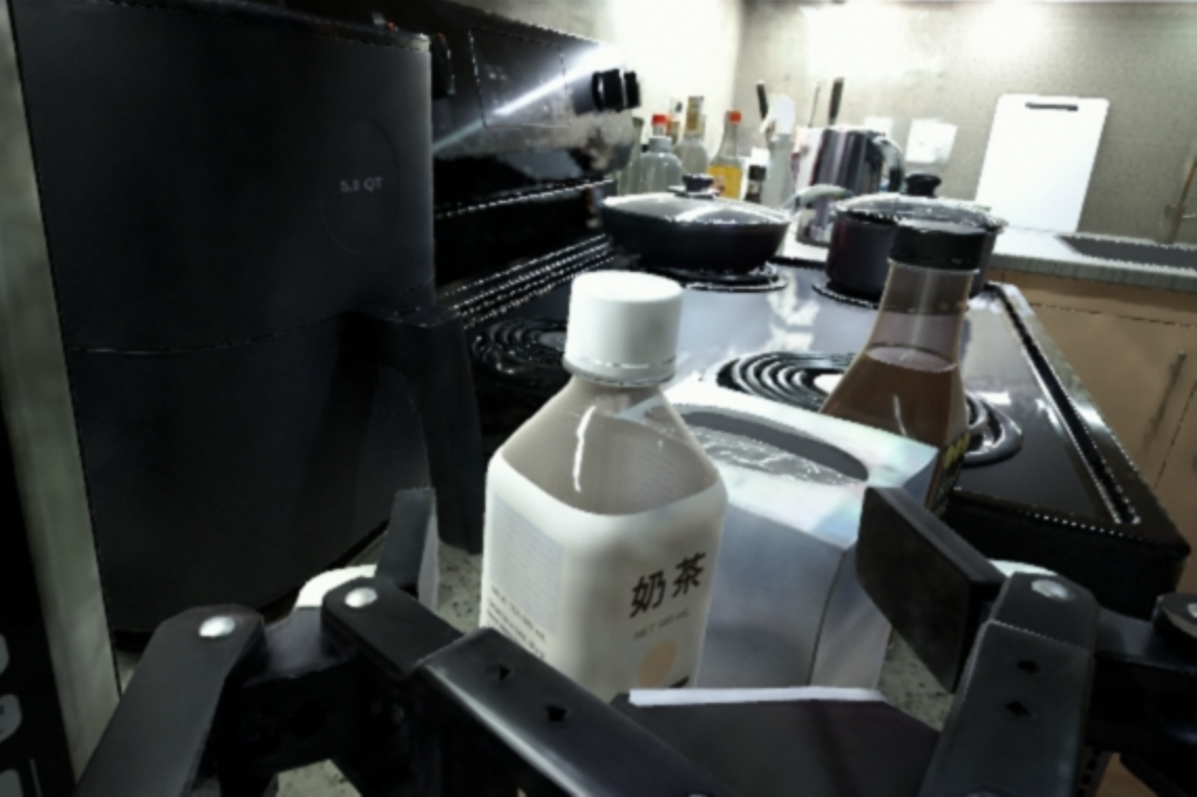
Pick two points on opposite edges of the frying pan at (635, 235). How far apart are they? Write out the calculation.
Actual span ≈ 22.8 cm
Edges: (605, 236), (778, 250)
Apparent span = √((778 − 605)² + (250 − 236)²) = 174 px
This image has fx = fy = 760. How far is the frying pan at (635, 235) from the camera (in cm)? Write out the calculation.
Depth = focal length × actual span / apparent span = 760 × 22.8 / 174 = 99.6 cm
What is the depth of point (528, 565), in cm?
21.3
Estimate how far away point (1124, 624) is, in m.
0.11
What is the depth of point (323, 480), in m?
0.40
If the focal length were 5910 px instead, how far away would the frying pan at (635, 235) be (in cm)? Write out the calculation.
Depth = focal length × actual span / apparent span = 5910 × 22.8 / 174 = 774.4 cm
